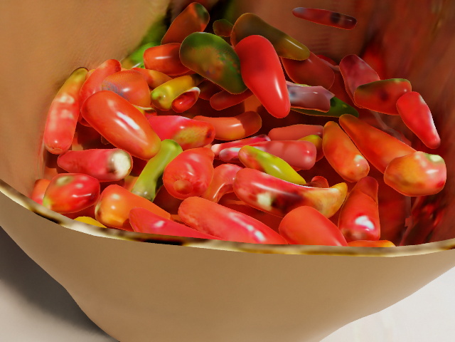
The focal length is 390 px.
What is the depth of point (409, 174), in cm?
28.3
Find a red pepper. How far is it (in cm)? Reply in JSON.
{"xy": [55, 140], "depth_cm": 32.7}
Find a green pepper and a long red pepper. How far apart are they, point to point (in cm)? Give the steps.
Green pepper: at (210, 52), depth ≈ 37.1 cm
Long red pepper: at (256, 77), depth ≈ 35.7 cm
Offset across the image ≈ 5.0 cm
Depth offset = 37.1 − 35.7 = 1.4 cm
Straight-line distance = √(offset across the image² + depth offset²) = √(5.0² + 1.4²) = 5.2 cm
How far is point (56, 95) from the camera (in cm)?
35.6
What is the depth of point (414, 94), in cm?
34.3
